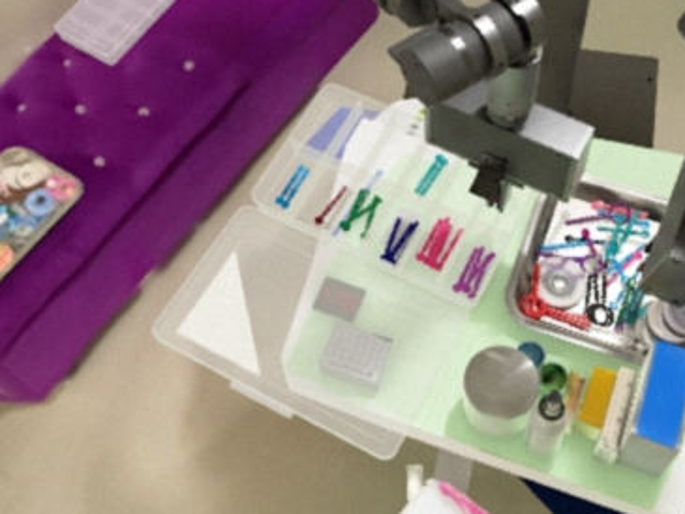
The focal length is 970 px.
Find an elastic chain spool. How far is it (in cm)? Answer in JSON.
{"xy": [547, 291], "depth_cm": 109.3}
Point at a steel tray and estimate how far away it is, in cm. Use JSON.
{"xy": [517, 287], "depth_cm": 108.8}
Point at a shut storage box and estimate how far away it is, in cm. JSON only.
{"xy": [121, 17], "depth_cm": 217.4}
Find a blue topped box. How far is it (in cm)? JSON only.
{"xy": [661, 377], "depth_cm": 93.9}
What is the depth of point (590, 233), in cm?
114.1
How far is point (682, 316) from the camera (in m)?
1.030
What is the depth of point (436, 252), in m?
1.133
